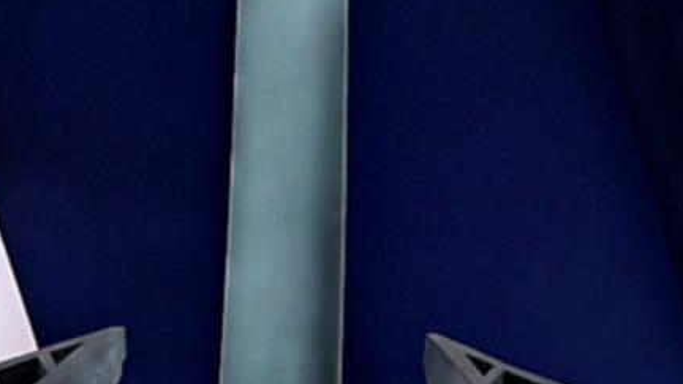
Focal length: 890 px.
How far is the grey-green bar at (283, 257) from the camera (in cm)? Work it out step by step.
Real size: about 1.7 cm
Edge pixels: (227, 256), (344, 260)
Apparent size = sqrt((344 - 227)^2 + (260 - 256)^2) = 117 px
Depth = focal length * real size / apparent size = 890 * 1.7 / 117 = 12.9 cm
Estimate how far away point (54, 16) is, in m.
0.15
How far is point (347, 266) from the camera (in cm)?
14.6
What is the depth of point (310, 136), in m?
0.13
